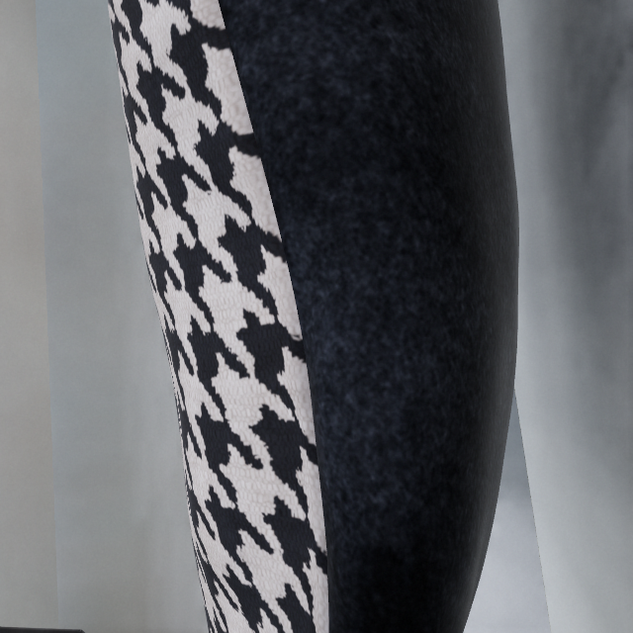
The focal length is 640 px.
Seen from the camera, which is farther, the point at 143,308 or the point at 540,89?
the point at 143,308

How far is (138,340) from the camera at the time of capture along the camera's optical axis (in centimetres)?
59.6

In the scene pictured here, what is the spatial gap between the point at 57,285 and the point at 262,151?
0.552m

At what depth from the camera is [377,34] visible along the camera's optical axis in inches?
4.26

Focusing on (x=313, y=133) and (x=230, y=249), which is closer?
(x=313, y=133)

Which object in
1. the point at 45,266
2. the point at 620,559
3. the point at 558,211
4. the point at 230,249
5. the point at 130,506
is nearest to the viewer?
the point at 230,249

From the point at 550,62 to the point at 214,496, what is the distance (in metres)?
0.302

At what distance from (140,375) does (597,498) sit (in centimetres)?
40.0

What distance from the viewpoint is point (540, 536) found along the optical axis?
515 mm

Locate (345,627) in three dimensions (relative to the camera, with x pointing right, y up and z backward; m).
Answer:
(0.005, -0.054, -0.112)

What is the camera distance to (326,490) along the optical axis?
0.118 metres

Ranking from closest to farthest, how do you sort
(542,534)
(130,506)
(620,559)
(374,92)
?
(374,92) → (620,559) → (542,534) → (130,506)

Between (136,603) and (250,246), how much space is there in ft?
1.742

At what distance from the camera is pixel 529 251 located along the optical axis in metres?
0.437

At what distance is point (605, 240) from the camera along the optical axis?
0.953 feet

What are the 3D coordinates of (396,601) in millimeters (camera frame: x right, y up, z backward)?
(13, -47, -105)

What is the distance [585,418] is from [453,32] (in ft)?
0.939

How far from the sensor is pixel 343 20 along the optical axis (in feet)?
0.352

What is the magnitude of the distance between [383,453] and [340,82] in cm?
6.3

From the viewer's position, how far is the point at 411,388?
10.8 centimetres

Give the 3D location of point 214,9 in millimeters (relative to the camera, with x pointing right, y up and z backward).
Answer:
(-19, 56, -117)

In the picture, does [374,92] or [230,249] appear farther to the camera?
[230,249]

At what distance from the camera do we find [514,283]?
154mm
